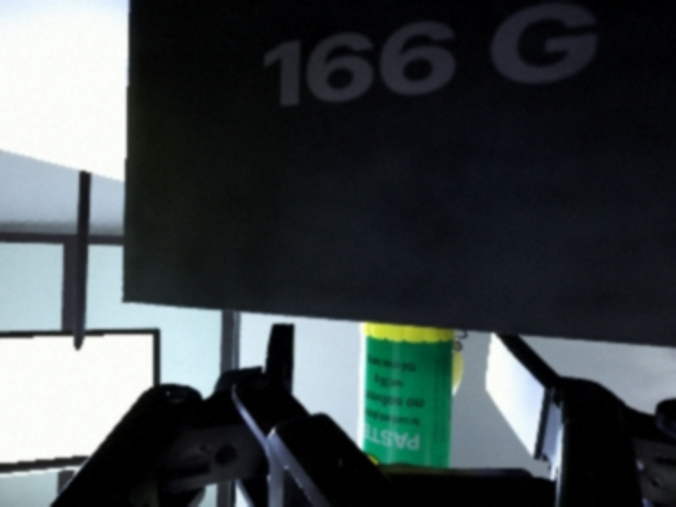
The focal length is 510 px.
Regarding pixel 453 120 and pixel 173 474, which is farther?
pixel 173 474

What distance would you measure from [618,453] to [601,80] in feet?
0.217

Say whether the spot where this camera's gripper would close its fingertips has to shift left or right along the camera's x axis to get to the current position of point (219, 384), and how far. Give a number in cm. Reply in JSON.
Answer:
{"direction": "left", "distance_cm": 4.6}

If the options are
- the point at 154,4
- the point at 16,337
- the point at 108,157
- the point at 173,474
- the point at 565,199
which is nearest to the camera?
the point at 565,199

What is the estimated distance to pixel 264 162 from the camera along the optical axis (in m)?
0.078

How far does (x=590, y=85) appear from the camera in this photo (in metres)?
0.064

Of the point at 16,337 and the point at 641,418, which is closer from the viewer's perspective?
the point at 641,418

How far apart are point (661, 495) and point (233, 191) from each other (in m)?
0.115

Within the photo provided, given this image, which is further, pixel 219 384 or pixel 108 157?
pixel 108 157

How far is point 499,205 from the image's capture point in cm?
6.8

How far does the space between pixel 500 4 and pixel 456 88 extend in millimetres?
12

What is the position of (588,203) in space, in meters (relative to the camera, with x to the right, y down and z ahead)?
(0.030, -0.006, 0.064)

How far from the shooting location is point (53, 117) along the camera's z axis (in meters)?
0.251

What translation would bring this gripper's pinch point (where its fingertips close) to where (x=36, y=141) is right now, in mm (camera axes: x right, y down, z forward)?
(-209, -103, 139)

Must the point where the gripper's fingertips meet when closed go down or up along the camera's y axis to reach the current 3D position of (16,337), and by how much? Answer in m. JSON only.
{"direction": "down", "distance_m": 0.097}

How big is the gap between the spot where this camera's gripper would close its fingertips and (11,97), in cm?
19.8

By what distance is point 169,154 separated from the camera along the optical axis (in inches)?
3.31

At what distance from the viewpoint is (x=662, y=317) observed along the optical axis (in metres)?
0.062

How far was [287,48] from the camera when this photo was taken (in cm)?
7.7

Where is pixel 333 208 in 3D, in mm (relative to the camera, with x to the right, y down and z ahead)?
(-1, -7, 75)

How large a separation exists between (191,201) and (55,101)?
0.185m

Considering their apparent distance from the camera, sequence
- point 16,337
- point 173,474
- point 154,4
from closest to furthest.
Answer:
point 154,4 → point 173,474 → point 16,337

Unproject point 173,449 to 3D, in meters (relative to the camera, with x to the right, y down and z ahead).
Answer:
(-0.036, 0.042, 0.107)

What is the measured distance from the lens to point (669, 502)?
4.64 inches

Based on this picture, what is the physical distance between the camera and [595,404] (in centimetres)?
11.8

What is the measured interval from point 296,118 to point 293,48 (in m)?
0.011

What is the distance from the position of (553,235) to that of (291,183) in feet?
0.121
